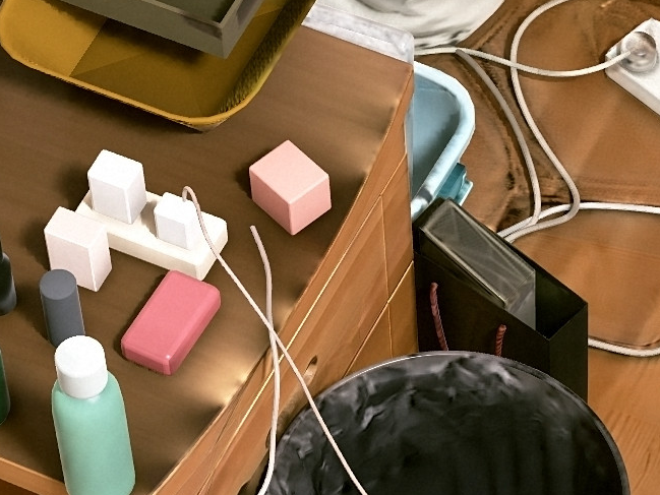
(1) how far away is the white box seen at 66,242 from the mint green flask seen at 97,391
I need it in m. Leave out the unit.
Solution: 0.21
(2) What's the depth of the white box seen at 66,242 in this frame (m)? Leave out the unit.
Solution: 3.09
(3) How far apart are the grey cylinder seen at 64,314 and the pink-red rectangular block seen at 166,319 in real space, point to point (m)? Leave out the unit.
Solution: 0.08
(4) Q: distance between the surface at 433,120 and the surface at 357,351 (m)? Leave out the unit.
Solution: 0.35
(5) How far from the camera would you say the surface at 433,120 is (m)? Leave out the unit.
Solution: 3.65
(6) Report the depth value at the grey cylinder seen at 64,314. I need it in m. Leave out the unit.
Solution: 3.06
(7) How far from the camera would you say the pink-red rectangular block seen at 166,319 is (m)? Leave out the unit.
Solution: 3.08
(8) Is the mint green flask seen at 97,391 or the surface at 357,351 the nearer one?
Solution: mint green flask seen at 97,391
